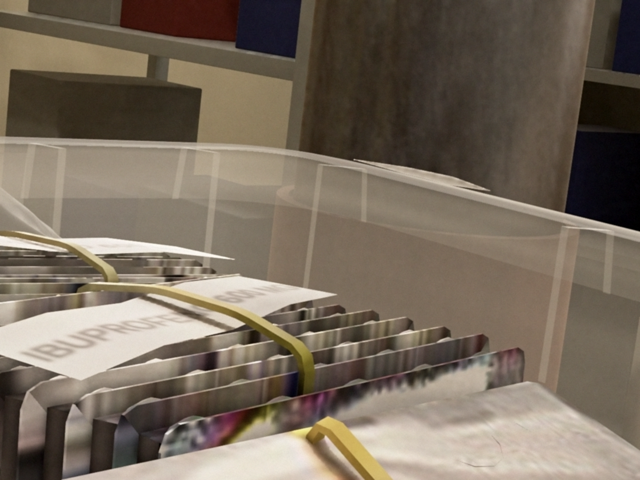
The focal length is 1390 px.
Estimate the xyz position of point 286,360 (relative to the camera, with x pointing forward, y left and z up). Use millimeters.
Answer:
(227, 5, -20)

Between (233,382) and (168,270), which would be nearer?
(233,382)

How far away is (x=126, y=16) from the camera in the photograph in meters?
2.173

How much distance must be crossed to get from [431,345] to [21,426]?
8.4cm

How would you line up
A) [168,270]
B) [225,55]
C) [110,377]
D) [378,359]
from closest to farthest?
1. [110,377]
2. [378,359]
3. [168,270]
4. [225,55]

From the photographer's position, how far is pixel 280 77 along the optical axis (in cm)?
176.4

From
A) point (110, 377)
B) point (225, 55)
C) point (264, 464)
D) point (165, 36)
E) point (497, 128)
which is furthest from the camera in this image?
point (165, 36)

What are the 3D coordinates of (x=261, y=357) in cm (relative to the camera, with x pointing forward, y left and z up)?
(23.4, 1.0, -2.0)

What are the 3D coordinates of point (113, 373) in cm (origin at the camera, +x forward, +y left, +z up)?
(20.5, 3.0, -2.0)

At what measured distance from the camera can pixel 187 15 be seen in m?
2.065

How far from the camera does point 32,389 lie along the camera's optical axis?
7.56 inches

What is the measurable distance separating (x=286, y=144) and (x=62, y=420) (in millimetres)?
1547

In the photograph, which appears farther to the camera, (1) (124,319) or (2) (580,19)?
(2) (580,19)

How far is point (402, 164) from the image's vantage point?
2.402 feet

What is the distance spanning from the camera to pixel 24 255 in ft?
1.046

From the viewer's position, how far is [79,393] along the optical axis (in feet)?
0.655

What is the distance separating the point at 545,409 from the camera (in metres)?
0.235

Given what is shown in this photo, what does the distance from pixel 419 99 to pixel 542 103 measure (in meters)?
0.068

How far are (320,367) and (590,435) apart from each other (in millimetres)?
48

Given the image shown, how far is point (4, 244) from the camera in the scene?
0.284 m

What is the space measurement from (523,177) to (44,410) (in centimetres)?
57.0

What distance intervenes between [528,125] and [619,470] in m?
0.525

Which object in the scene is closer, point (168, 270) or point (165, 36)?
point (168, 270)
